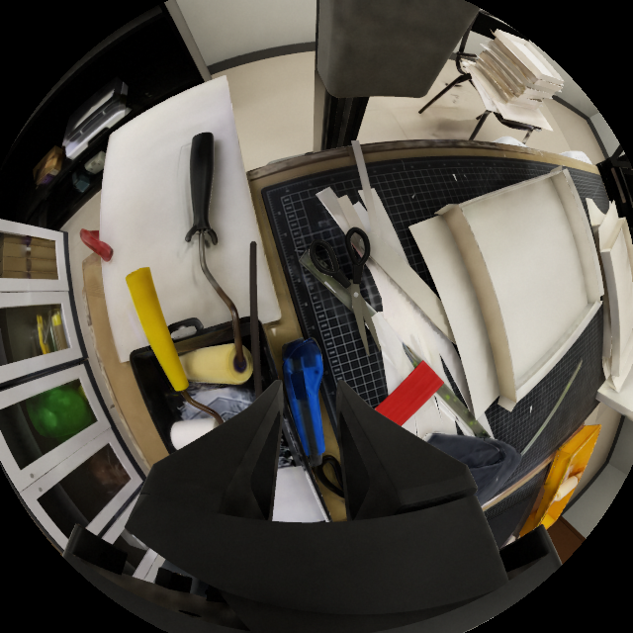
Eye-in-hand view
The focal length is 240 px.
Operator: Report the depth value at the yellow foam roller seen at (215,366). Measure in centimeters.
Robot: The camera is 18.1 cm from the yellow foam roller seen at (215,366).
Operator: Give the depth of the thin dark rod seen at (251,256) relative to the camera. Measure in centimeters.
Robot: Roughly 16.1 cm.
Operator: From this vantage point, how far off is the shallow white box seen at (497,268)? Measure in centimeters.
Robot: 24.5 cm from the camera.
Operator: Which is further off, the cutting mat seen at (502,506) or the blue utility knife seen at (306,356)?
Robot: The cutting mat, I'd say.
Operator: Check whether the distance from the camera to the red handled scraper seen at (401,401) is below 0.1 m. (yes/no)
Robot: no
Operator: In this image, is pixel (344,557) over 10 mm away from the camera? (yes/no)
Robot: yes
